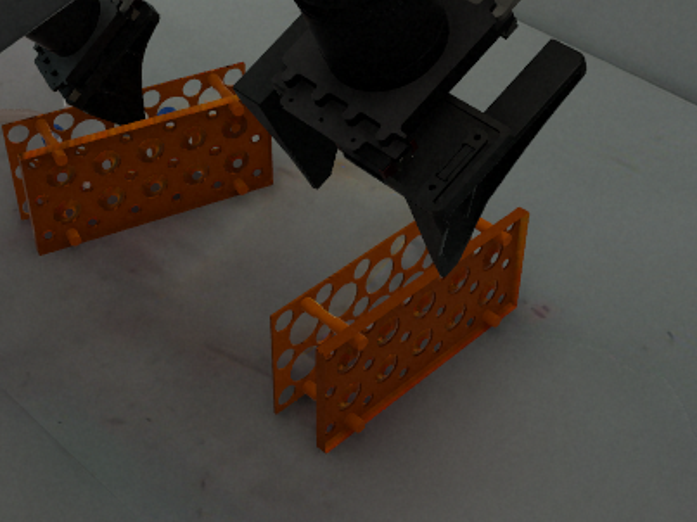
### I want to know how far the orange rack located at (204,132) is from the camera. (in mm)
The depth is 1043 millimetres.

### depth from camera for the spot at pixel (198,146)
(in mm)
Somewhere near 1048 millimetres.

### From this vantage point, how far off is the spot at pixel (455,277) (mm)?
Its depth is about 901 millimetres.

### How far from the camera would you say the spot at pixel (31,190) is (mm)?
993 millimetres or so.

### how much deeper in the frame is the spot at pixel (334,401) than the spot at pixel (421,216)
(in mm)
The gap is 327 millimetres.

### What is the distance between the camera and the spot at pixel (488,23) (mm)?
Approximately 529 millimetres.

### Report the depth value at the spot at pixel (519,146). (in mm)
The depth is 551 millimetres.

